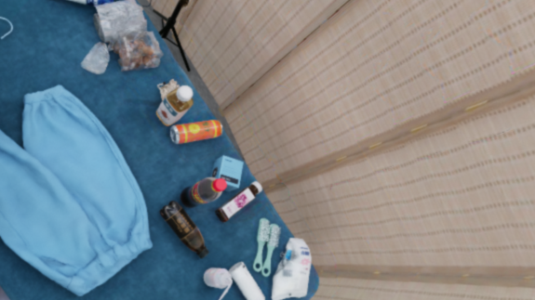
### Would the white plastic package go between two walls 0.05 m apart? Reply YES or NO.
NO.

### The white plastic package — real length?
Around 0.19 m.

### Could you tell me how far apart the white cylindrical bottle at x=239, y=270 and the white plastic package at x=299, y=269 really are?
Around 0.19 m.

